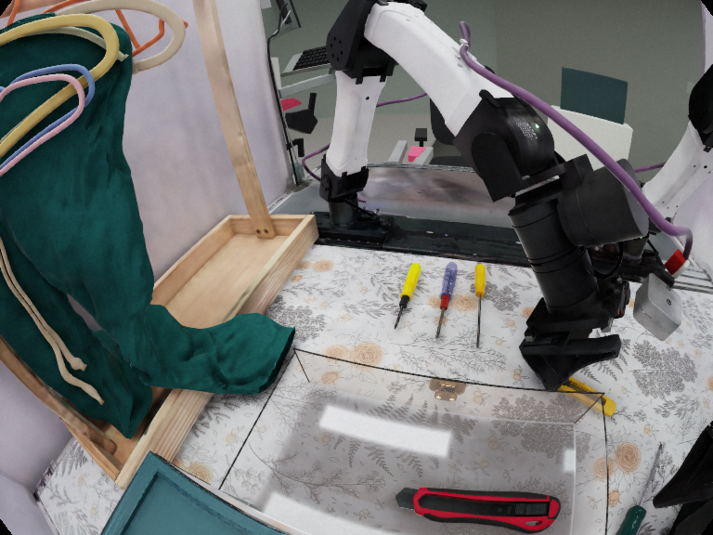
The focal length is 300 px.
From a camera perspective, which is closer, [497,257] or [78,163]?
[78,163]

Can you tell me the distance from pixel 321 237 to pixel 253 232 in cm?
16.5

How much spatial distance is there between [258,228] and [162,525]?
59.0 centimetres

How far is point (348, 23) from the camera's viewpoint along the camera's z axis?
0.893 ft

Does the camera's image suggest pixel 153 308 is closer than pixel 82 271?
No

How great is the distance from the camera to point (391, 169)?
0.946m

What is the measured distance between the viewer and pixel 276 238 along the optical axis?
64.3 cm

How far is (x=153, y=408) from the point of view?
0.319 meters

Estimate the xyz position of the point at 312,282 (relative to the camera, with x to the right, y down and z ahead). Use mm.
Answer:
(-77, 27, 519)

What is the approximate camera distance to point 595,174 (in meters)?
0.161

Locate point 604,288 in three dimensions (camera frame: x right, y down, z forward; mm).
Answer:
(232, 20, 214)

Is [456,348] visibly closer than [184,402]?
No

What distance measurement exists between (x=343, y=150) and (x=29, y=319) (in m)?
0.524

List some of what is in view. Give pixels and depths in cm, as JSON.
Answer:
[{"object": "yellow-orange screwdriver", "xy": [482, 280], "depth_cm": 44.5}, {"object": "computer keyboard", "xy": [307, 59], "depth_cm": 84.3}, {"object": "beige clothes hanger", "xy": [170, 19], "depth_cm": 17.0}, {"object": "wooden clothes rack", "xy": [267, 255], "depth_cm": 58.9}, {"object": "red utility knife", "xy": [474, 503], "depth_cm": 20.0}, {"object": "yellowish clothes hanger", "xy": [97, 71], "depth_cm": 13.9}]

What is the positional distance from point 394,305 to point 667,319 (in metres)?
0.362

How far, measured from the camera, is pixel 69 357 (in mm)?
244

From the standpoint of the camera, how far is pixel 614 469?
0.189m

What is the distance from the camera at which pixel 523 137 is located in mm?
195
